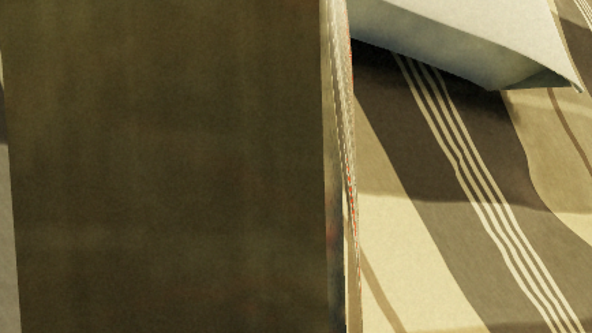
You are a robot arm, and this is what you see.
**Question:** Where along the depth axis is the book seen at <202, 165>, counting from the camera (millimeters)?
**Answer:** ~99 millimeters

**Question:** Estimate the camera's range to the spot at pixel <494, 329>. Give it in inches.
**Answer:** ~24.3 inches

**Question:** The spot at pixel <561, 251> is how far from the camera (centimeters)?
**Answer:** ~73.6 centimeters

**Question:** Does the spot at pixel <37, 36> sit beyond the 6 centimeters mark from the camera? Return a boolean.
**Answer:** true

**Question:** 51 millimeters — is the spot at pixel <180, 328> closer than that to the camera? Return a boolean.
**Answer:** false

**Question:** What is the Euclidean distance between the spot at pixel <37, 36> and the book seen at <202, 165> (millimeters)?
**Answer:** ~15 millimeters

